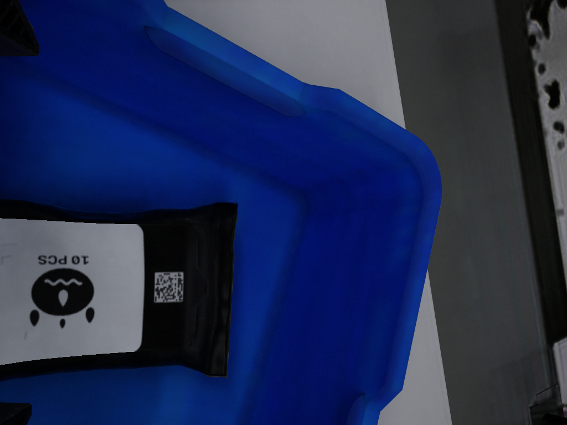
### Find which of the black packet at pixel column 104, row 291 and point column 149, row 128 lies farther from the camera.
point column 149, row 128

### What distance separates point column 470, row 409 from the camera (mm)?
1500

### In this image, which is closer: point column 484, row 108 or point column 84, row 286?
point column 84, row 286

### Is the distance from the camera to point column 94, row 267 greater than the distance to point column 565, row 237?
Nope

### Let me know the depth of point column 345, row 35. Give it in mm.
379

